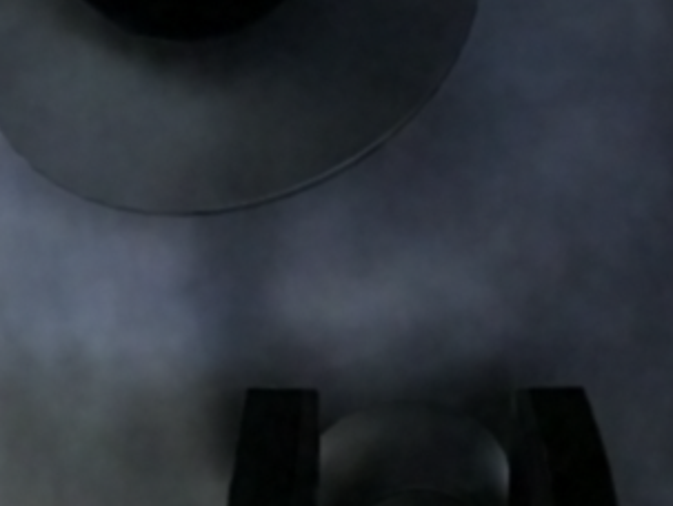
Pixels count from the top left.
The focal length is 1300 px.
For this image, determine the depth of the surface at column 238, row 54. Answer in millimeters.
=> 137 mm
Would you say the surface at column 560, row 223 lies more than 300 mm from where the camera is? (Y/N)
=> N
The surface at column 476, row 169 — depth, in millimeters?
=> 132 mm
